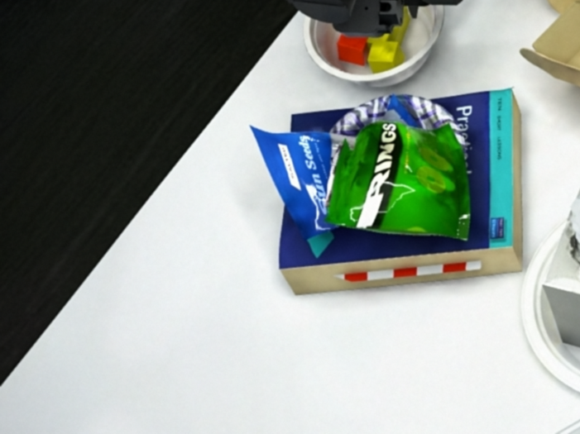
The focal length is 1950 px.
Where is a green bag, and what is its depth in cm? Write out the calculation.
Location: (433, 188)
Edge pixels: (331, 170), (468, 182)
Apparent span = √((468 − 331)² + (182 − 170)²) = 138 px
Physical span ≈ 13.5 cm
Distance from the camera = focal length × physical span / apparent span = 1950 × 13.5 / 138 = 190.8 cm
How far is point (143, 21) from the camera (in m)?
3.23
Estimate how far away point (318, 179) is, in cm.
193.7
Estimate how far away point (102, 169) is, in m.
3.10
